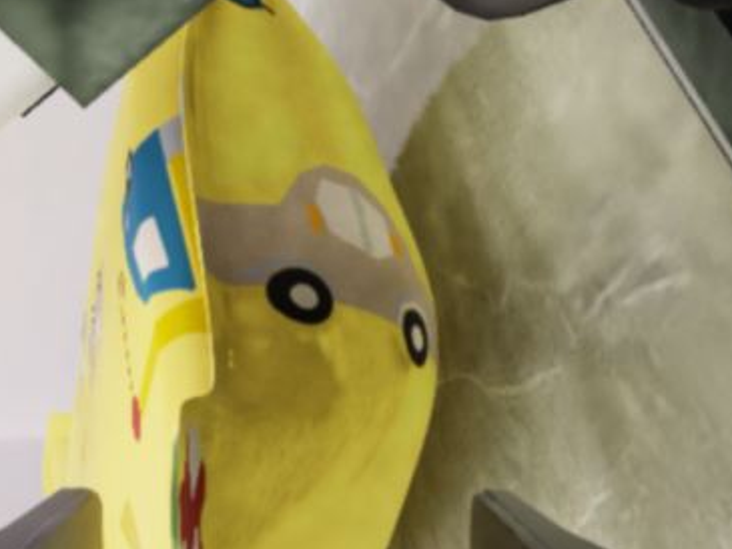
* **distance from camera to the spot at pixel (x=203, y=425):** 18.5 centimetres.
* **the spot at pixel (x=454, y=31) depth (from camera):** 32.8 centimetres.
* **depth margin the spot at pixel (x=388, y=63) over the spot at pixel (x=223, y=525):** 18.8 centimetres.
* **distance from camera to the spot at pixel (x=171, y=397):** 21.8 centimetres.
